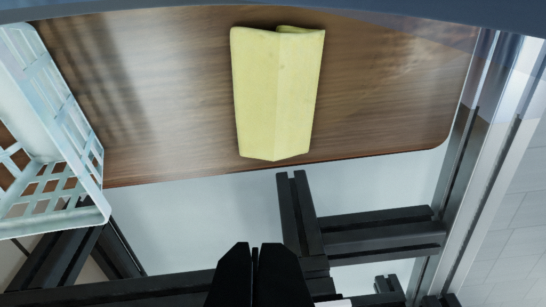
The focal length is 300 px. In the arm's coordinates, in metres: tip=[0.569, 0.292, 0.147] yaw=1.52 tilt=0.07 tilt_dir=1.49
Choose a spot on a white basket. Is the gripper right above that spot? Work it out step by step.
White basket: pixel (53, 140)
Going straight down, the gripper lands at: (254, 90)
Error right in the image ≈ -0.115 m
Error up in the image ≈ -0.002 m
Image right, in the arm's axes = (cos(yaw), sin(yaw)) = (cos(1.52), sin(1.52)) = (0.051, 0.999)
Image up, in the arm's axes = (-sin(yaw), cos(yaw)) = (-0.999, 0.051)
Move = error right × image right + error up × image up = -0.115 × (0.051, 0.999) + (-0.002) × (-0.999, 0.051) = (-0.004, -0.115) m
New position = tip + move = (0.569, 0.292) + (-0.004, -0.115) = (0.565, 0.177) m
Distance to move = √((-0.004)² + (-0.115)²) = 0.115 m
Lined up (within 0.02 m)? 0.115 ≥ 0.02, so no
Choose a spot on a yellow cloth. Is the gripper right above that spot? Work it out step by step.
Yellow cloth: pixel (270, 108)
Going straight down, the gripper lands at: (254, 90)
Error right in the image ≈ 0.012 m
Error up in the image ≈ -0.012 m
Image right, in the arm's axes = (cos(yaw), sin(yaw)) = (cos(1.52), sin(1.52)) = (0.051, 0.999)
Image up, in the arm's axes = (-sin(yaw), cos(yaw)) = (-0.999, 0.051)
Move = error right × image right + error up × image up = 0.012 × (0.051, 0.999) + (-0.012) × (-0.999, 0.051) = (0.013, 0.011) m
New position = tip + move = (0.569, 0.292) + (0.013, 0.011) = (0.582, 0.303) m
Distance to move = √(0.013² + 0.011²) = 0.017 m
Lined up (within 0.02 m)? 0.017 < 0.02, so yes
